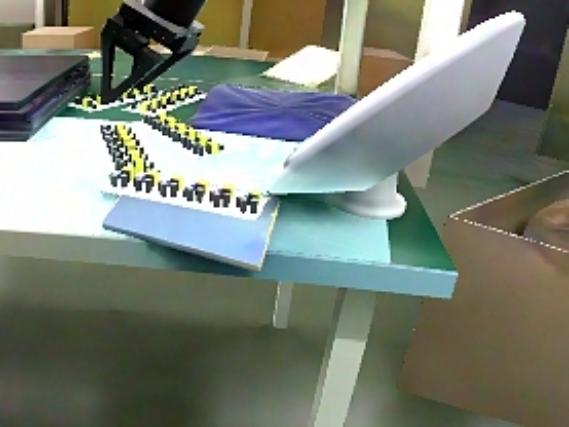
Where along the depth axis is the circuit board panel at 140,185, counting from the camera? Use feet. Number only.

2.1

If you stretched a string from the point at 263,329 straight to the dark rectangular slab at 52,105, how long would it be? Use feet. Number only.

3.4

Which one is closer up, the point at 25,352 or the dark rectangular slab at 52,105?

dark rectangular slab at 52,105

